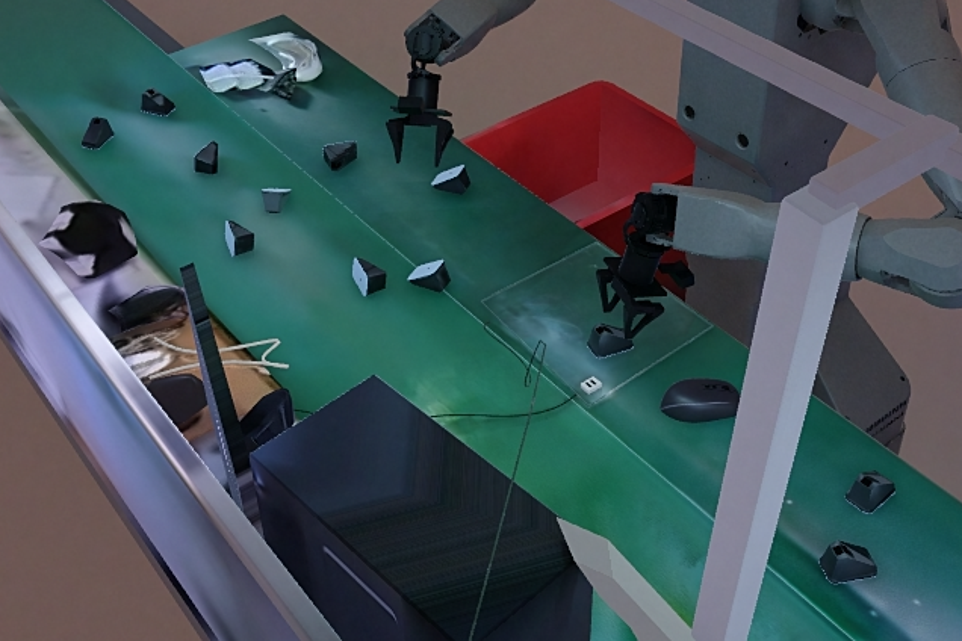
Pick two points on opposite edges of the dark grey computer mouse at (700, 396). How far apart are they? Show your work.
Actual span ≈ 6.9 cm
Opposite edges: (700, 377), (700, 421)
Span in the image = 421 − 377 = 44 px
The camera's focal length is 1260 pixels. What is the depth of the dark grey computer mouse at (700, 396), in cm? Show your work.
Depth = focal length × actual span ÷ span in the image = 1260 × 6.9 ÷ 44 = 197.6 cm
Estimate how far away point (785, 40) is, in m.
2.007
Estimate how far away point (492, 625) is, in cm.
121.1
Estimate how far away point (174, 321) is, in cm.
217.9
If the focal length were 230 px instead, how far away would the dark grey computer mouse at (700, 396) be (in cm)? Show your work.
Depth = focal length × actual span ÷ span in the image = 230 × 6.9 ÷ 44 = 36.1 cm
